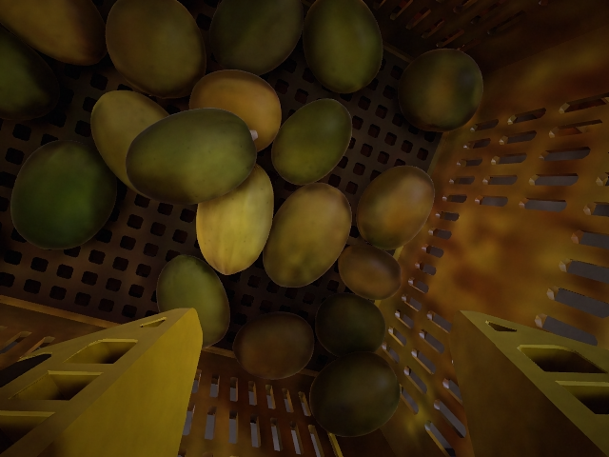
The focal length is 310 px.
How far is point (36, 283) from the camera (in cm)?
25.9
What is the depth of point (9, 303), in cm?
24.9
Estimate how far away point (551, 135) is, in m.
0.20
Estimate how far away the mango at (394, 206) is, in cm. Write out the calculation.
Real size ~ 7.9 cm
Opposite edges: (368, 242), (422, 170)
Size in the image = sqrt((422 - 368)**2 + (242 - 170)**2) = 90 px
Distance = focal length * real size / size in the image = 310 * 7.9 / 90 = 27.2 cm
